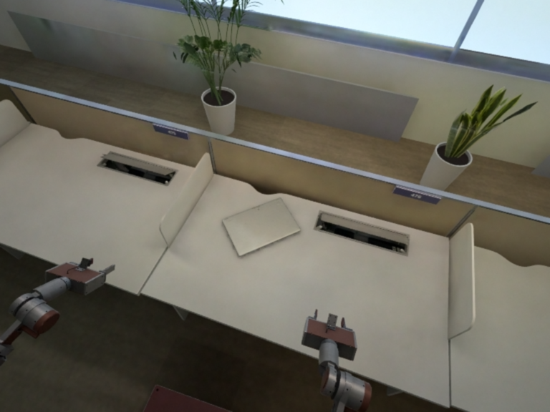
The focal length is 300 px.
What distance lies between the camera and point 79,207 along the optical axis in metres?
1.696

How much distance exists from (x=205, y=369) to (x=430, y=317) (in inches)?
53.53

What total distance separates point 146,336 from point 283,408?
38.67 inches

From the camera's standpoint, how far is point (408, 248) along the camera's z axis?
5.275 ft

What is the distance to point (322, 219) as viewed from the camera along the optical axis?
1650 mm

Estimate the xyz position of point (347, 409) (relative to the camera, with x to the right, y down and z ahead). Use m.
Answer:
(0.168, 0.472, 0.700)

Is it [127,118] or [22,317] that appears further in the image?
[127,118]

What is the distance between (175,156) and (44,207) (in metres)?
0.763

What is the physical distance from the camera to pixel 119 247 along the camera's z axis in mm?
1556

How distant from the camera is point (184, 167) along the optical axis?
190.4cm

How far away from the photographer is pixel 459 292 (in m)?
1.364

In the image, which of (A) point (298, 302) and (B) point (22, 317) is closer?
(B) point (22, 317)

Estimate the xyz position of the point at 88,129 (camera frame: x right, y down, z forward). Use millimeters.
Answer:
(-1234, -504, 2000)

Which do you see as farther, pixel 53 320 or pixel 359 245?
pixel 359 245

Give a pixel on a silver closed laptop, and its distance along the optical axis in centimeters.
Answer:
(245,227), 162.8 centimeters

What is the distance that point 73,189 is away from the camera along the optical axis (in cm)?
177.0

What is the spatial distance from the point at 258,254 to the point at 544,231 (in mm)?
1383

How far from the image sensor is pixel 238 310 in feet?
4.539
